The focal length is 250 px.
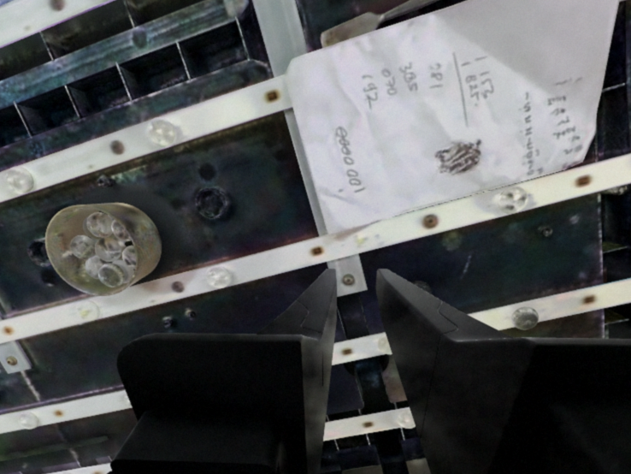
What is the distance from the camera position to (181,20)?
5.45 inches

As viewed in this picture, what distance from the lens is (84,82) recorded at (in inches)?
5.99

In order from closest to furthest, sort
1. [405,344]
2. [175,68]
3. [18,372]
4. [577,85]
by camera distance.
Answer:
[405,344] < [577,85] < [175,68] < [18,372]

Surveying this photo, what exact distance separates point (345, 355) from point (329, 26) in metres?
0.199

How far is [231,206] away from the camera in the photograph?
0.160 metres

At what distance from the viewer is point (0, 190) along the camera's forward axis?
161 millimetres

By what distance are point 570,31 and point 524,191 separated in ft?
0.243

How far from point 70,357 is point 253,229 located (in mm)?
176

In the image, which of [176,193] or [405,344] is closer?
[405,344]

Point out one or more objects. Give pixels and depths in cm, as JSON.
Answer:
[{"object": "clear disc", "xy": [114, 271], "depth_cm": 15.5}, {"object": "white strip", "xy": [337, 431], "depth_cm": 19.4}, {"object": "white paper sheet", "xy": [386, 138], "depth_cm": 13.9}]

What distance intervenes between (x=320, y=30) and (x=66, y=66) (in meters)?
0.147

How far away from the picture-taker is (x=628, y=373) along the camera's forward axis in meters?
0.036

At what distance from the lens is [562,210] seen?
150mm

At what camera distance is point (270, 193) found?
0.516 ft

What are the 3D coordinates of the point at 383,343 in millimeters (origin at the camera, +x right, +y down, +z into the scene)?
(45, 71, 169)

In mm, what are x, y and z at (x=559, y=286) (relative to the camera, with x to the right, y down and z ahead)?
(155, 31, 161)

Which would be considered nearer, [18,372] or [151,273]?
[151,273]

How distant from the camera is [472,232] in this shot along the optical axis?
15.5 centimetres
